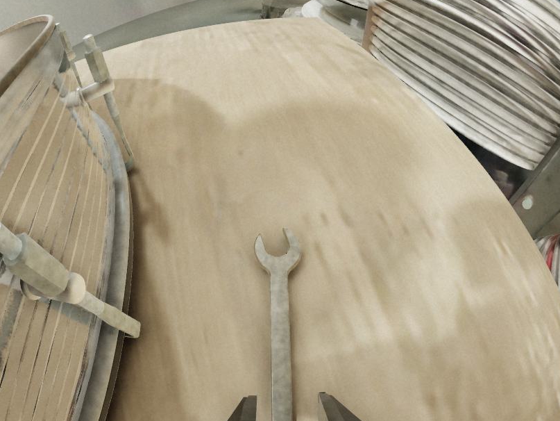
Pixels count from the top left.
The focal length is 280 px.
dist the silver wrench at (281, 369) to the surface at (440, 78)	29.1 cm
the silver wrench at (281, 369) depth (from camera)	8.6 cm
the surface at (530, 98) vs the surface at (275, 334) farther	the surface at (530, 98)
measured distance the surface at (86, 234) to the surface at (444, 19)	31.2 cm
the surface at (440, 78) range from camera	23.5 cm
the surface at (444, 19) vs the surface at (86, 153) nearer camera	the surface at (86, 153)
